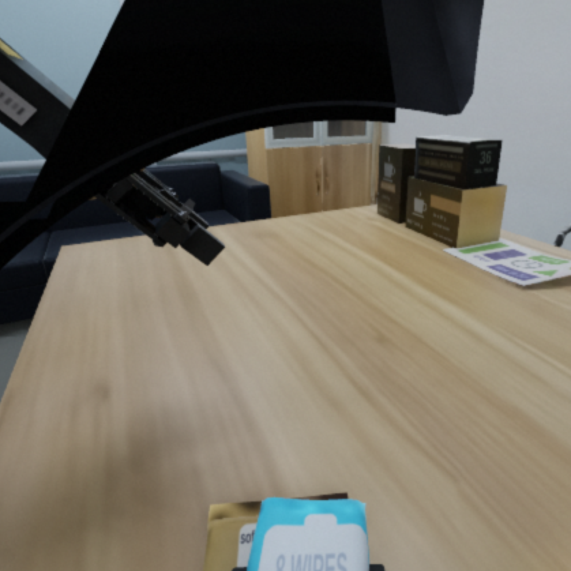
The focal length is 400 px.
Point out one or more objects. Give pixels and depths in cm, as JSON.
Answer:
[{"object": "black box", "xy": [472, 158], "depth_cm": 57.3}, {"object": "brown tea box", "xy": [442, 222], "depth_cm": 64.9}, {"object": "white printed leaflet", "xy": [530, 266], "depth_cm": 53.5}]

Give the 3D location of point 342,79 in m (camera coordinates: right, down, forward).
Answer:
(0.003, -0.009, 0.017)

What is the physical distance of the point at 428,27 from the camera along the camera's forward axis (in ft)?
0.058

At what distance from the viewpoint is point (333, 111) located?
0.055 ft

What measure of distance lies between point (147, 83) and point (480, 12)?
1.4 centimetres

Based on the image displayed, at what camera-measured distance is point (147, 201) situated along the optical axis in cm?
20.9

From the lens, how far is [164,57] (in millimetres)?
18

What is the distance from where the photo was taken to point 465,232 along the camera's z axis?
24.45 inches

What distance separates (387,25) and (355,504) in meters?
0.184

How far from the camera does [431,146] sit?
2.096 ft

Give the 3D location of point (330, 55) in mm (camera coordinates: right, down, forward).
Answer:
(2, -11, 17)

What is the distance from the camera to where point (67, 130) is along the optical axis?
0.017m

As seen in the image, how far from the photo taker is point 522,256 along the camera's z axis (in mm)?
578

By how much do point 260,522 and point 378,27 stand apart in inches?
7.27
